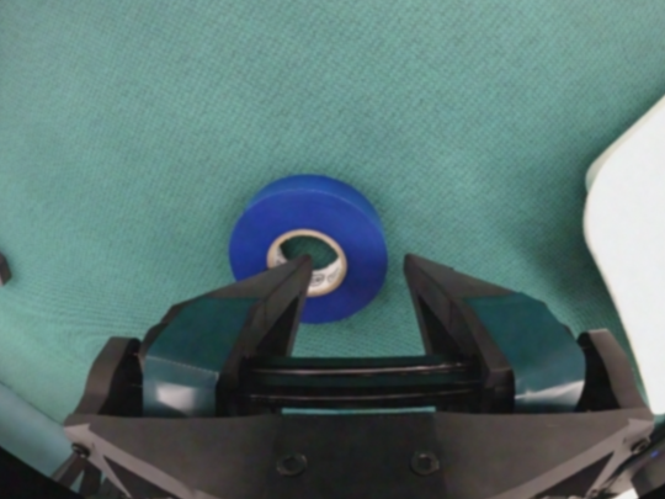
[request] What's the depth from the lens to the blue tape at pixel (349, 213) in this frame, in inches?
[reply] Approximately 6.1 inches.
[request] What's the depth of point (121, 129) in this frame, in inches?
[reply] Approximately 6.2 inches.
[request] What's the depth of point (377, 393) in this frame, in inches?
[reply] Approximately 3.3 inches.
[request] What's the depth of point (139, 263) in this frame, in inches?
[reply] Approximately 7.9 inches.
